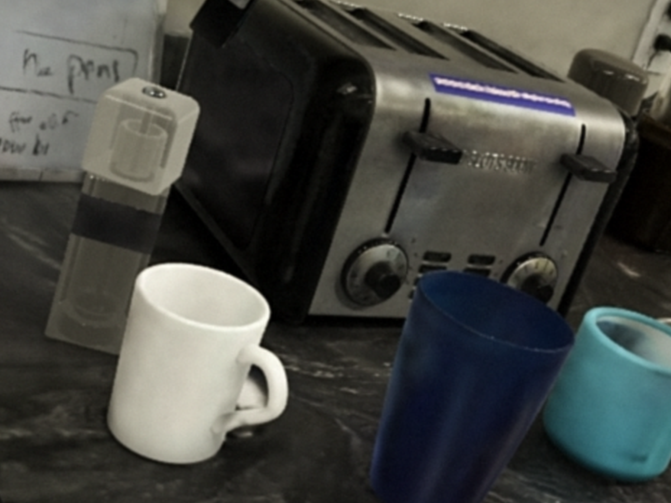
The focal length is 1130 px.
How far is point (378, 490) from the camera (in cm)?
61.0
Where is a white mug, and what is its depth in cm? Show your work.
Location: (194, 399)
Endpoints: (184, 463), (225, 273)
Apparent size = sqrt((225 - 184)**2 + (463 - 273)**2) = 194 px
True size ~ 10.3 cm
Distance from the camera = focal length * true size / apparent size = 1130 * 10.3 / 194 = 60.0 cm
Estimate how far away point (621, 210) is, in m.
1.184
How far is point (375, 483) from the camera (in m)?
0.612
